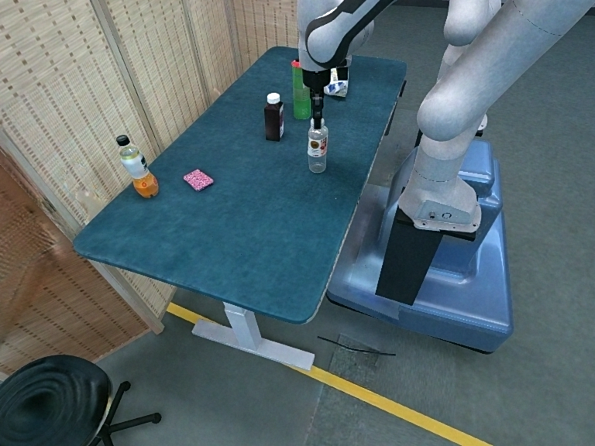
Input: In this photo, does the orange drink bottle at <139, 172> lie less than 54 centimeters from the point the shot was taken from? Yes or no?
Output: No
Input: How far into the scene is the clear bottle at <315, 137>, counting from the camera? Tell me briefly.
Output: The clear bottle at <315, 137> sits 100.1 centimeters from the camera.
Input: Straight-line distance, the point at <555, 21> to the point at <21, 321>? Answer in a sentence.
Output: The segment joining the point at <555, 21> and the point at <21, 321> has a length of 155.7 centimeters.
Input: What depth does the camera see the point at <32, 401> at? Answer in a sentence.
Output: The point at <32, 401> lies at roughly 96.7 centimeters from the camera.
